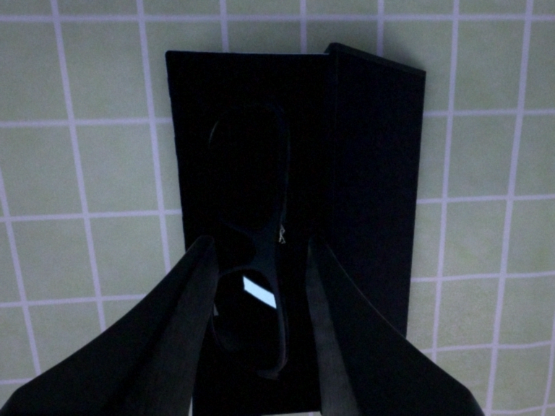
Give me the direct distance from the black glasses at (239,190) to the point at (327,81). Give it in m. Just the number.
0.059
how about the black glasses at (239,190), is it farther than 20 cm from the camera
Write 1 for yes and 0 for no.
0
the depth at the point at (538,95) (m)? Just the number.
0.153
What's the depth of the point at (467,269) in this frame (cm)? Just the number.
16.8
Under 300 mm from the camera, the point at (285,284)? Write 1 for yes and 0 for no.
1
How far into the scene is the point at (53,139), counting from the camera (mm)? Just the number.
141
